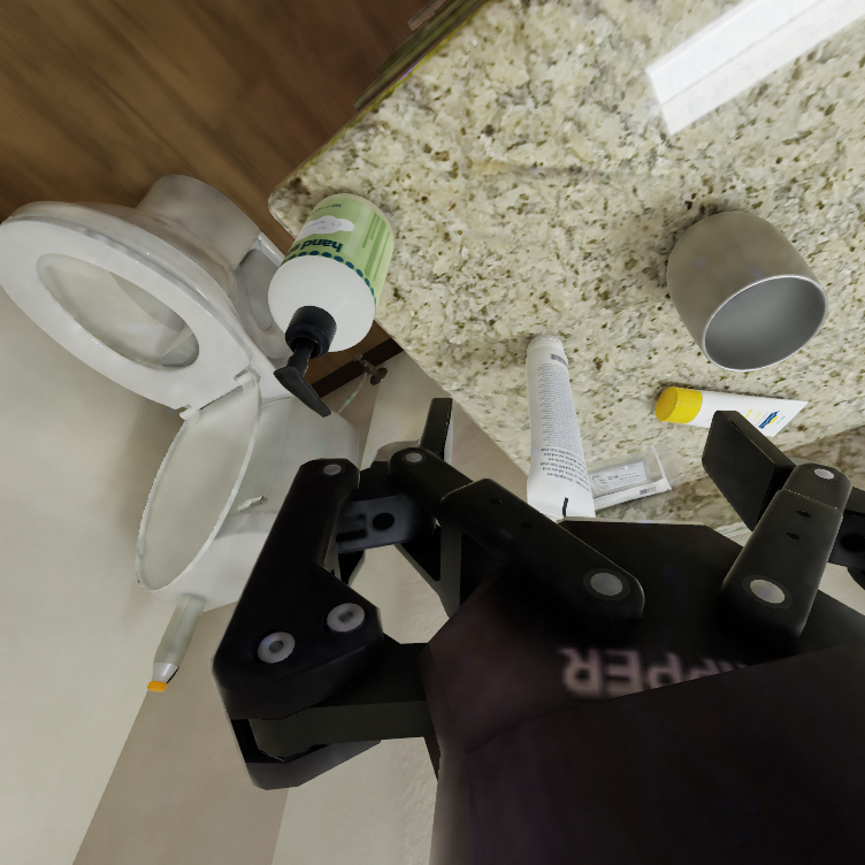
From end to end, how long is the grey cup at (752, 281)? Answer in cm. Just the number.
12.1
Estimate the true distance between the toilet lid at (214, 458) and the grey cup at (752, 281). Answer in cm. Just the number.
99.9
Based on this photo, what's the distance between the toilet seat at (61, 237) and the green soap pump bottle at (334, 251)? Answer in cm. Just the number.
83.8
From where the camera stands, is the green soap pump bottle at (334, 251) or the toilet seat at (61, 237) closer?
green soap pump bottle
